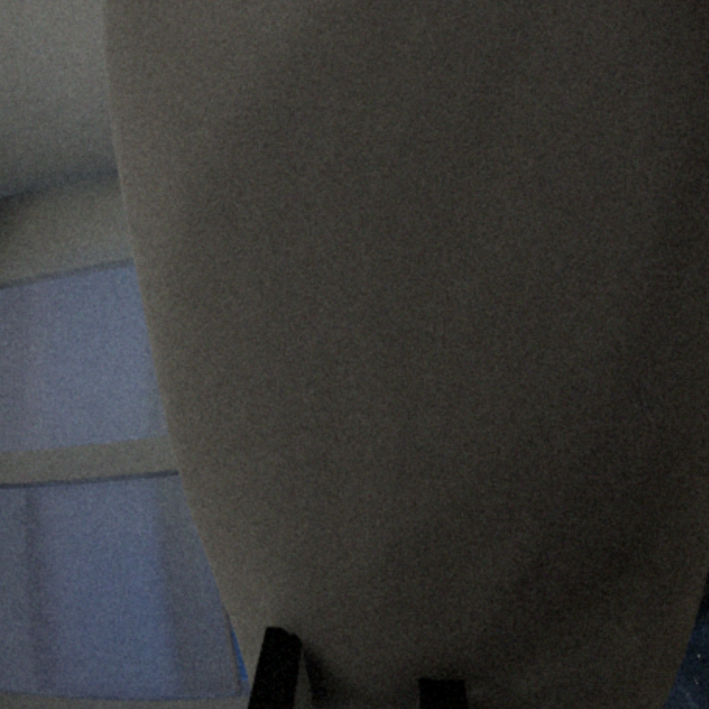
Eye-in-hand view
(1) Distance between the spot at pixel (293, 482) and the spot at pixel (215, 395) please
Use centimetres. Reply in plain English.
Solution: About 2.1cm apart.
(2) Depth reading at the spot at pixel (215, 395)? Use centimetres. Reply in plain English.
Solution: Looks like 9.2cm.
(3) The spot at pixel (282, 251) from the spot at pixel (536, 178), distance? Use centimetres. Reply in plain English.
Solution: About 3.6cm, straight-line.
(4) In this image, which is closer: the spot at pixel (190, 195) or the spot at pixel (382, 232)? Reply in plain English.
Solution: The spot at pixel (382, 232) is closest.
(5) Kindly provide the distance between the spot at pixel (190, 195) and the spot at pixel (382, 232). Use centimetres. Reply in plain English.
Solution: About 4.0cm apart.
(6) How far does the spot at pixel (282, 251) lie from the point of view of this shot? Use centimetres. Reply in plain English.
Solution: Estimated at 7.6cm.
